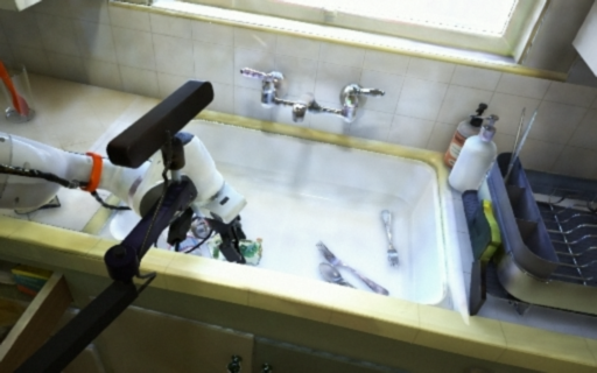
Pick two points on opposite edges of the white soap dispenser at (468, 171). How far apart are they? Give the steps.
Physical size ≈ 13.8 cm
Edge pixels: (459, 191), (484, 141)
Apparent size = √((484 − 459)² + (191 − 141)²) = 56 px
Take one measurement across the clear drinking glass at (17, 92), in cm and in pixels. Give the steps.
Physical size ≈ 14.6 cm
Edge pixels: (17, 62), (17, 122)
Apparent size = 122 − 62 = 60 px
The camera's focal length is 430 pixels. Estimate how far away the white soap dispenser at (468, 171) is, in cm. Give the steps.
Distance from the camera = focal length × physical size ÷ apparent size = 430 × 13.8 ÷ 56 = 106.0 cm
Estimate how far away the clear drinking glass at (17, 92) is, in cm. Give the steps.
Distance from the camera = focal length × physical size ÷ apparent size = 430 × 14.6 ÷ 60 = 104.6 cm
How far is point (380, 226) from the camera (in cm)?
119.6
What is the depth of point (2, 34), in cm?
119.0
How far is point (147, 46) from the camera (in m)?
1.131
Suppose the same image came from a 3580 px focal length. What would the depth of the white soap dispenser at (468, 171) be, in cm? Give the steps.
Distance from the camera = focal length × physical size ÷ apparent size = 3580 × 13.8 ÷ 56 = 882.2 cm
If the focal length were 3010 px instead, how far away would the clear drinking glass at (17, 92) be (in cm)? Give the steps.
Distance from the camera = focal length × physical size ÷ apparent size = 3010 × 14.6 ÷ 60 = 732.4 cm
